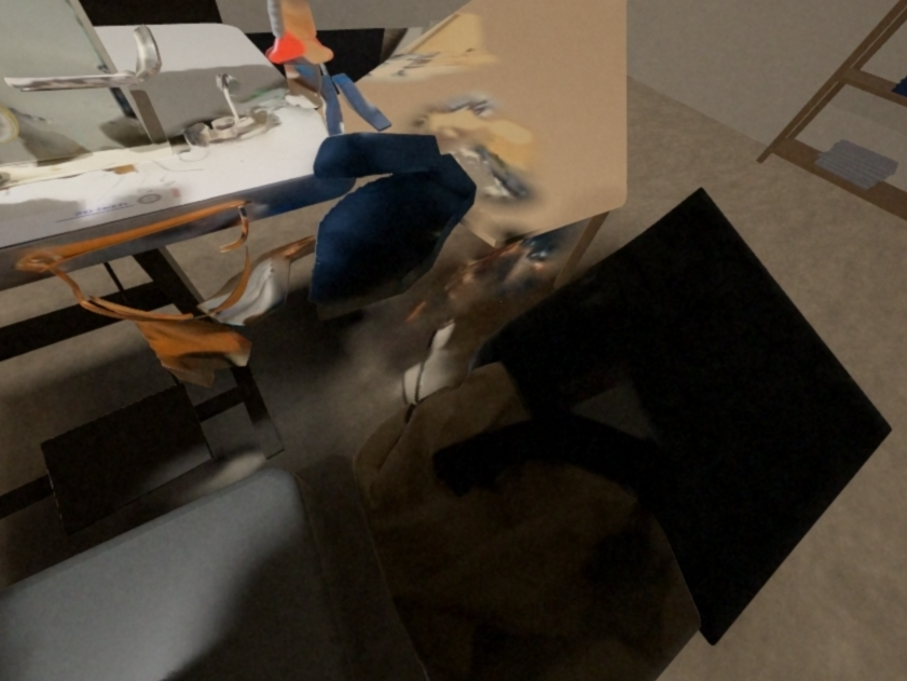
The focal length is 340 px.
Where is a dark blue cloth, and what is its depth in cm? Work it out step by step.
Location: (427, 202)
Edges: (389, 297), (396, 134)
Span in the image = sqrt((396 - 389)**2 + (297 - 134)**2) = 163 px
Physical span ~ 21.9 cm
Distance = focal length * physical span / span in the image = 340 * 21.9 / 163 = 45.7 cm
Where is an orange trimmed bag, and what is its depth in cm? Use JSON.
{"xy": [186, 354], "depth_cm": 41.6}
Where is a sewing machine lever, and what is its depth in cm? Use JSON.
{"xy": [143, 46], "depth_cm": 32.1}
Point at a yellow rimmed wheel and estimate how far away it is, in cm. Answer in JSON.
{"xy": [0, 124], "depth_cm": 28.6}
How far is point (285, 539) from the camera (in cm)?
58.5
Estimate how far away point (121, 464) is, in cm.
78.0
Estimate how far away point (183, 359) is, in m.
0.42
